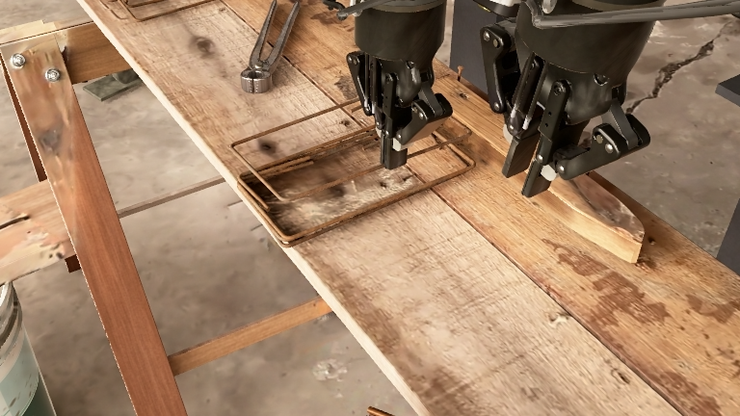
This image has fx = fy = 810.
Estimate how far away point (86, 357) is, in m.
1.589
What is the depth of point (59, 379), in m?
1.549
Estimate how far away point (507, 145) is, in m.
0.799
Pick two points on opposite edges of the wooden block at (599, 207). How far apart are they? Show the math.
Physical size ≈ 5.0 cm
Endpoints: (580, 234), (611, 193)
Size in the image = √((611 - 580)² + (234 - 193)²) = 51 px
